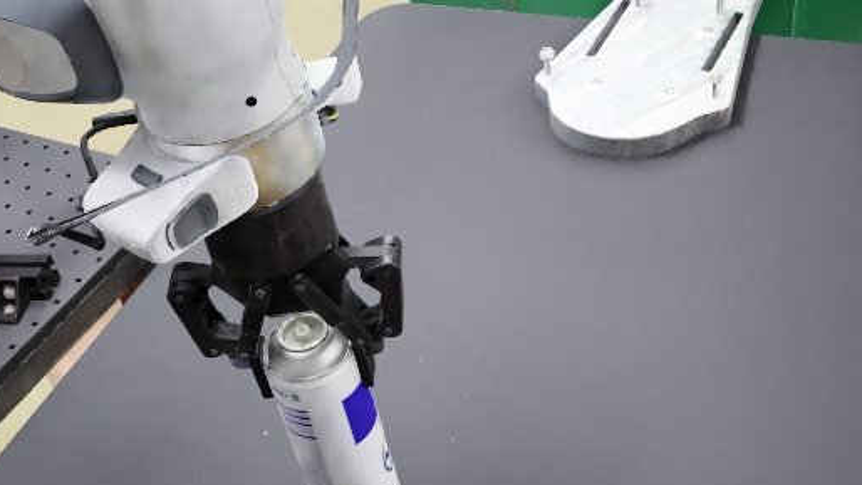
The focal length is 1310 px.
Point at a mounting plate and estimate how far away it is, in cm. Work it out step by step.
Location: (654, 51)
Endpoints: (535, 78), (739, 78)
Apparent size = 739 − 535 = 204 px
Actual size ≈ 18.5 cm
Distance from the camera = focal length × actual size ÷ apparent size = 1310 × 18.5 ÷ 204 = 118.8 cm
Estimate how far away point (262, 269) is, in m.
0.717
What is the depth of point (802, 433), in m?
0.919
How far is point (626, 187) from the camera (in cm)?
114.5
